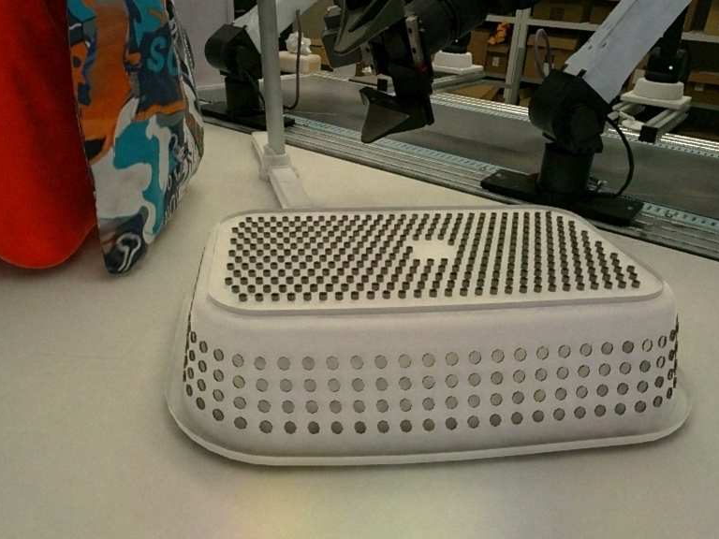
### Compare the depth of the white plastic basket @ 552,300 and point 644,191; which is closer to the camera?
white plastic basket @ 552,300

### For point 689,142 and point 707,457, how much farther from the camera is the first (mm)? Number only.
730

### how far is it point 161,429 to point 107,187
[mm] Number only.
241

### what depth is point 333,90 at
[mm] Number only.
1375

